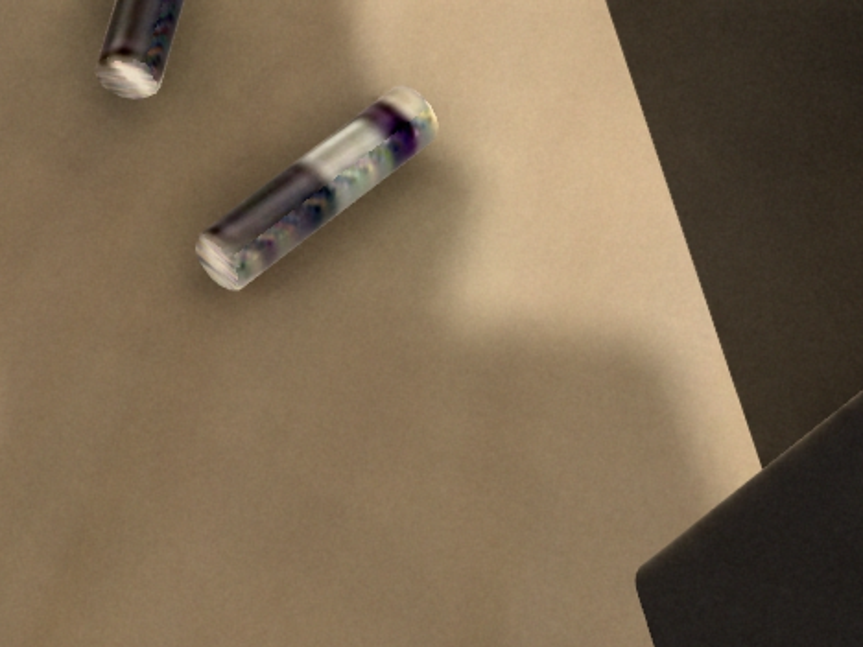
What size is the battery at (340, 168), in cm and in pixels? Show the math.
True span: about 4.4 cm
Endpoints: (206, 271), (427, 102)
Span in the image = sqrt((427 - 206)^2 + (271 - 102)^2) = 278 px
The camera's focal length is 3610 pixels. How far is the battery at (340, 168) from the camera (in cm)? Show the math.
Depth = focal length * true span / span in the image = 3610 * 4.4 / 278 = 57.1 cm
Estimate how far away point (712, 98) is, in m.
0.32
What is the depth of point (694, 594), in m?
0.29
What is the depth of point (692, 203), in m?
0.33
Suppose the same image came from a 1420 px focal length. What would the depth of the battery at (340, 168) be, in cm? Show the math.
Depth = focal length * true span / span in the image = 1420 * 4.4 / 278 = 22.5 cm
